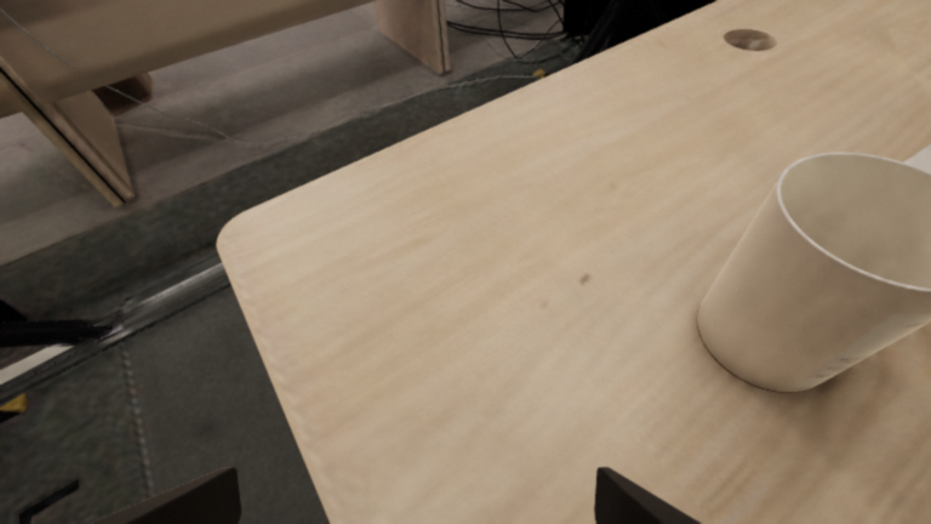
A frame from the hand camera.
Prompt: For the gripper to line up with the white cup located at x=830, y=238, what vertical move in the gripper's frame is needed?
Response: 4.7 centimetres up.

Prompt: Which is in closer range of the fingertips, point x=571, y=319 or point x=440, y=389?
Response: Point x=440, y=389.

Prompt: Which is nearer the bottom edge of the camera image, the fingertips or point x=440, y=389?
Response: The fingertips.

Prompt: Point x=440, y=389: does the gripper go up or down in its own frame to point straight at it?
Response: Down.

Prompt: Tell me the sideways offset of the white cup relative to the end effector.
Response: 19.6 centimetres to the right.

